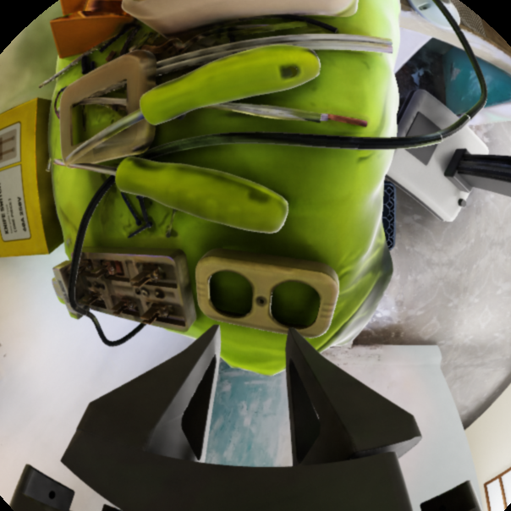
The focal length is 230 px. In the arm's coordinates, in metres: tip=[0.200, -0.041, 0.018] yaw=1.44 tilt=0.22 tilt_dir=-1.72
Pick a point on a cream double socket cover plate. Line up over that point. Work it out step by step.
Cream double socket cover plate: at (263, 282)
Spot straight below the gripper: (264, 307)
Gap right in the image ≈ -0.002 m
Gap up in the image ≈ 0.017 m
Image right, in the arm's axes = (cos(yaw), sin(yaw)) = (cos(1.44), sin(1.44)) = (0.130, 0.991)
Image up, in the arm's axes = (-sin(yaw), cos(yaw)) = (-0.991, 0.130)
Move = gap right × image right + gap up × image up = -0.002 × (0.130, 0.991) + 0.017 × (-0.991, 0.130) = (-0.017, 0.000) m
New position = tip + move = (0.200, -0.041) + (-0.017, 0.000) = (0.183, -0.041) m
Distance to move = √((-0.017)² + 0.000²) = 0.017 m
Lined up already (within 0.02 m)? 0.017 < 0.02, so yes
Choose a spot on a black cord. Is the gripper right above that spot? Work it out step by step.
Black cord: at (409, 140)
Spot straight below the gripper: (264, 307)
Gap right in the image ≈ 0.065 m
Gap up in the image ≈ 0.102 m
Image right, in the arm's axes = (cos(yaw), sin(yaw)) = (cos(1.44), sin(1.44)) = (0.130, 0.991)
Image up, in the arm's axes = (-sin(yaw), cos(yaw)) = (-0.991, 0.130)
Move = gap right × image right + gap up × image up = 0.065 × (0.130, 0.991) + 0.102 × (-0.991, 0.130) = (-0.093, 0.078) m
New position = tip + move = (0.200, -0.041) + (-0.093, 0.078) = (0.107, 0.037) m
Distance to move = √((-0.093)² + 0.078²) = 0.121 m
Lined up (within 0.02 m)? 0.121 ≥ 0.02, so no
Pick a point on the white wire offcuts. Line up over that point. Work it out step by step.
White wire offcuts: at (370, 46)
Spot straight below the gripper: (264, 307)
Gap right in the image ≈ 0.044 m
Gap up in the image ≈ 0.153 m
Image right, in the arm's axes = (cos(yaw), sin(yaw)) = (cos(1.44), sin(1.44)) = (0.130, 0.991)
Image up, in the arm's axes = (-sin(yaw), cos(yaw)) = (-0.991, 0.130)
Move = gap right × image right + gap up × image up = 0.044 × (0.130, 0.991) + 0.153 × (-0.991, 0.130) = (-0.146, 0.063) m
New position = tip + move = (0.200, -0.041) + (-0.146, 0.063) = (0.054, 0.022) m
Distance to move = √((-0.146)² + 0.063²) = 0.159 m
Lined up already (within 0.02 m)? 0.159 ≥ 0.02, so no
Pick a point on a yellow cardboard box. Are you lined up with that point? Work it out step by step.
Yellow cardboard box: at (21, 200)
Spot straight below the gripper: (264, 307)
Gap right in the image ≈ -0.247 m
Gap up in the image ≈ 0.071 m
Image right, in the arm's axes = (cos(yaw), sin(yaw)) = (cos(1.44), sin(1.44)) = (0.130, 0.991)
Image up, in the arm's axes = (-sin(yaw), cos(yaw)) = (-0.991, 0.130)
Move = gap right × image right + gap up × image up = -0.247 × (0.130, 0.991) + 0.071 × (-0.991, 0.130) = (-0.102, -0.236) m
New position = tip + move = (0.200, -0.041) + (-0.102, -0.236) = (0.098, -0.277) m
Distance to move = √((-0.102)² + (-0.236)²) = 0.257 m
Lined up (within 0.02 m)? 0.257 ≥ 0.02, so no
